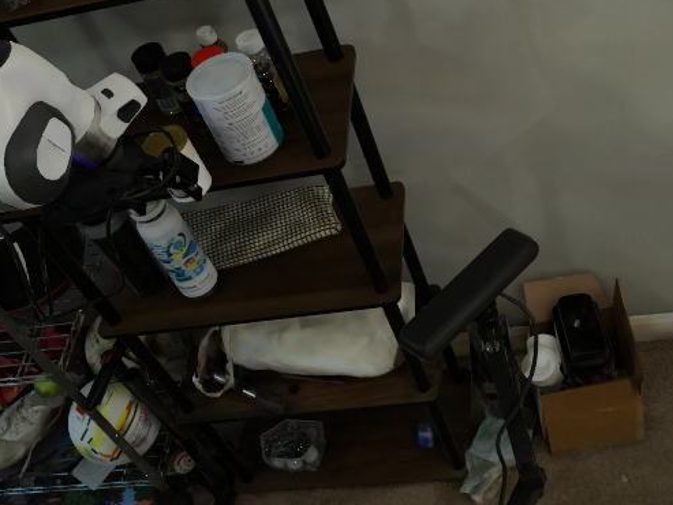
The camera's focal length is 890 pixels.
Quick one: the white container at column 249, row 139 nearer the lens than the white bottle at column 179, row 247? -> Yes.
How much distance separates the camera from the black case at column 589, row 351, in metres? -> 1.91 m.
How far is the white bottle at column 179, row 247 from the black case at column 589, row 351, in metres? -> 0.91 m.
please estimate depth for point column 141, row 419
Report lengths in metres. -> 2.06 m.
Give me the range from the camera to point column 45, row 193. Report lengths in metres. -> 0.97 m.
